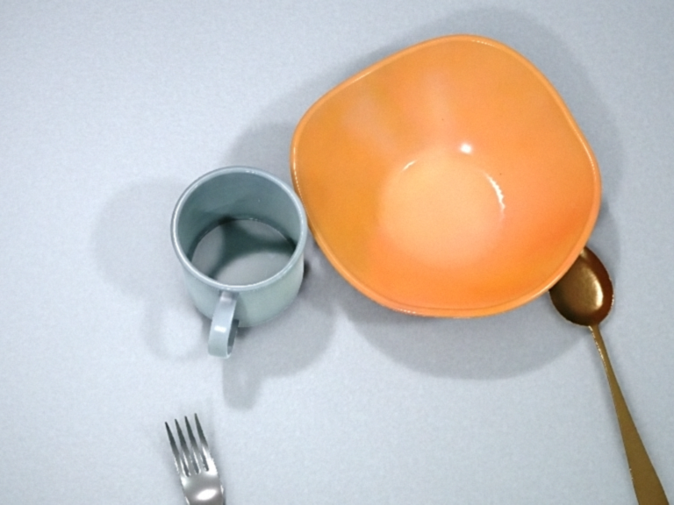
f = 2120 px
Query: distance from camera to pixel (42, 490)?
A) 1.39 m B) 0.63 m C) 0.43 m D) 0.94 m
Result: A
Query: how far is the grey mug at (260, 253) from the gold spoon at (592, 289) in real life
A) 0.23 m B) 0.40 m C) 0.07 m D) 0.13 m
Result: A
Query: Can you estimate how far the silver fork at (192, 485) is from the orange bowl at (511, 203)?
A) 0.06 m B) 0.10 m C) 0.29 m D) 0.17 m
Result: C
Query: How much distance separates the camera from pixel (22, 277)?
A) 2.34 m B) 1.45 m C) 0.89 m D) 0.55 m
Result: B
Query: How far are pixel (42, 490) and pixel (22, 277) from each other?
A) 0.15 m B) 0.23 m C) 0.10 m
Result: A
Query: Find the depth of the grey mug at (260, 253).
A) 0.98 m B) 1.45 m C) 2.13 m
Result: B
